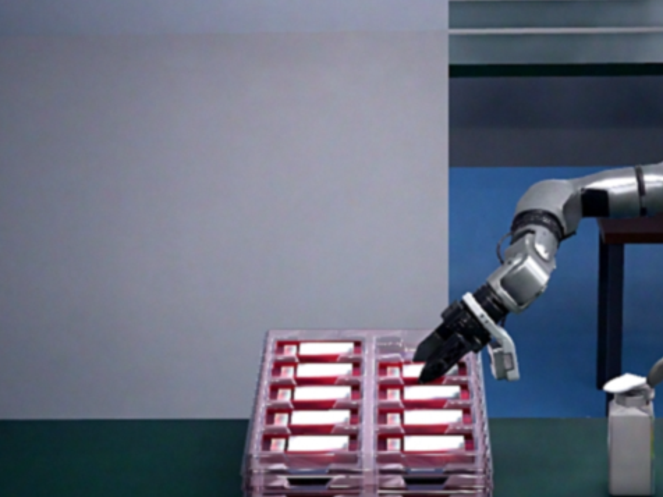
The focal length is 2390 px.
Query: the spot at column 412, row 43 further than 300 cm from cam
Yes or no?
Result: yes
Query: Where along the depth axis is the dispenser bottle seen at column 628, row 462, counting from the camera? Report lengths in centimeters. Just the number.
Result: 292
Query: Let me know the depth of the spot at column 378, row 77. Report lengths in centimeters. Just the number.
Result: 401
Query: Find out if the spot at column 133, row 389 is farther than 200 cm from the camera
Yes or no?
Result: yes
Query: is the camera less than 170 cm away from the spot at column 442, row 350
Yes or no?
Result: no
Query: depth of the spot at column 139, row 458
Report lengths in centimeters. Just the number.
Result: 308
